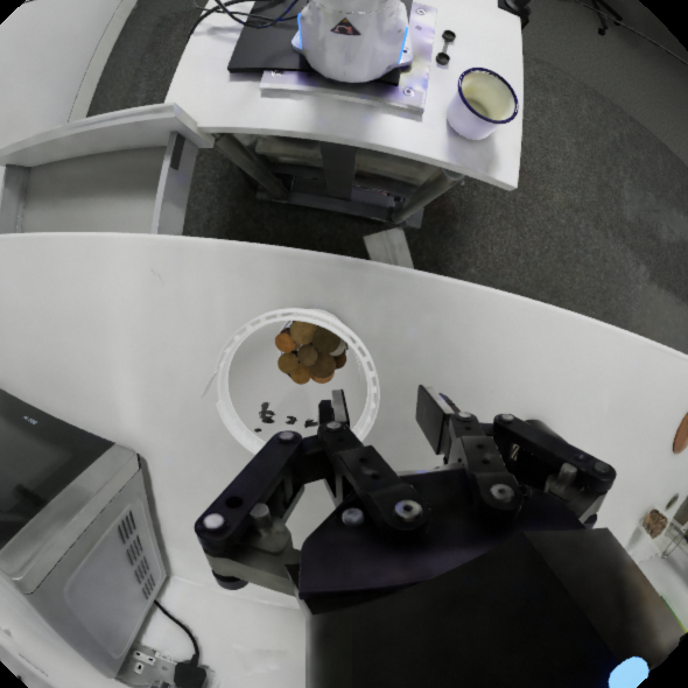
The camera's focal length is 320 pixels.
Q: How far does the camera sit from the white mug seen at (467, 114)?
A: The white mug seen at (467, 114) sits about 0.332 m away.
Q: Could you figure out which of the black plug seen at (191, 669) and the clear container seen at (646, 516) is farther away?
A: The clear container is the farther one.
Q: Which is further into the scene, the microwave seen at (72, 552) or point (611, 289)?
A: The more distant is point (611, 289).
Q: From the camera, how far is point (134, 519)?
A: It's 0.304 m away.
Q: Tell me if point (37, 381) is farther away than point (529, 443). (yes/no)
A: Yes.
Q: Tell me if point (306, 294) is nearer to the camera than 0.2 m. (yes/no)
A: No.
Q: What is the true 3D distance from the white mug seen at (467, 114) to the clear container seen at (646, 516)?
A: I'd say 0.849 m.
